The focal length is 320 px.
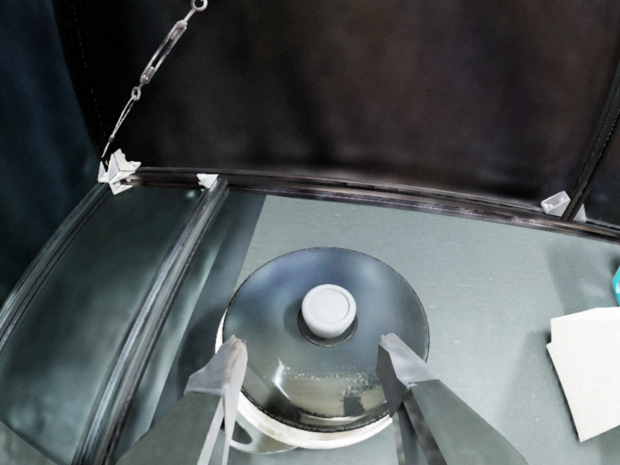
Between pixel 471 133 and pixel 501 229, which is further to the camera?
pixel 501 229

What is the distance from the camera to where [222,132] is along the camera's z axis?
13.03 inches

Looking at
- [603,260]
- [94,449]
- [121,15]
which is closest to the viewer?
[94,449]

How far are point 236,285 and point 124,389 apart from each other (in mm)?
127

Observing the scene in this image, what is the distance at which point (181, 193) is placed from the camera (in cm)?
36.0

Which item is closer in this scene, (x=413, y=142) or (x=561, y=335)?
(x=561, y=335)

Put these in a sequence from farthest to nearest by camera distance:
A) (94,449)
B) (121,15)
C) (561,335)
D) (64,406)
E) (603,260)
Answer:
(603,260), (121,15), (561,335), (64,406), (94,449)

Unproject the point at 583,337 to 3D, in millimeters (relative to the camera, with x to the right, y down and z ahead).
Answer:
(209, 77, 166)

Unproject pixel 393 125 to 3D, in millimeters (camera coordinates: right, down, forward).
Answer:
(85, -108, 300)

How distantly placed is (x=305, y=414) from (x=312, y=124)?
26.8 cm

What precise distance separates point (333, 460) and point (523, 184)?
349mm

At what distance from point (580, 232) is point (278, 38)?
1.424ft

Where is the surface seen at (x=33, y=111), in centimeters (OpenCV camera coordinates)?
(-28.2, -12.9, 21.8)

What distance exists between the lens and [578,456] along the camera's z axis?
0.447 feet

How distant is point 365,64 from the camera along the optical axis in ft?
0.857

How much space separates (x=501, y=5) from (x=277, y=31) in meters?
0.208

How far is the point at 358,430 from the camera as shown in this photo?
0.171 m

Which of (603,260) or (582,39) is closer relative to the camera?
(582,39)

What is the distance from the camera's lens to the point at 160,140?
34.4 cm

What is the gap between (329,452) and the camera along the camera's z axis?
0.542ft

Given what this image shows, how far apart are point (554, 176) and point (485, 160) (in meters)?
0.102

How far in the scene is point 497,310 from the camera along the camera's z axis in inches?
9.59

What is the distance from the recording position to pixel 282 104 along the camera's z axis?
0.301m
